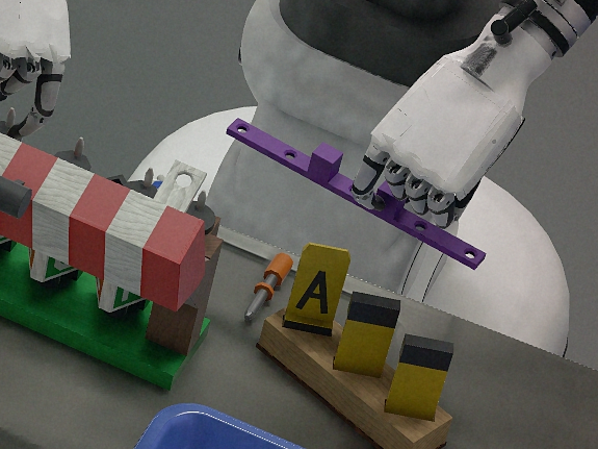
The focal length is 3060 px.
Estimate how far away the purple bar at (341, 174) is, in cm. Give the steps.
Real size ≈ 21.3 cm
Edge pixels: (238, 117), (486, 254)
Size in the image = sqrt((486 - 238)^2 + (254 - 117)^2) = 283 px
Depth = focal length * real size / size in the image = 3060 * 21.3 / 283 = 230.3 cm
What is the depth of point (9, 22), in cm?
212.2
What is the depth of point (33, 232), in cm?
212.9
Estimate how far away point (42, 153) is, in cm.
211.4
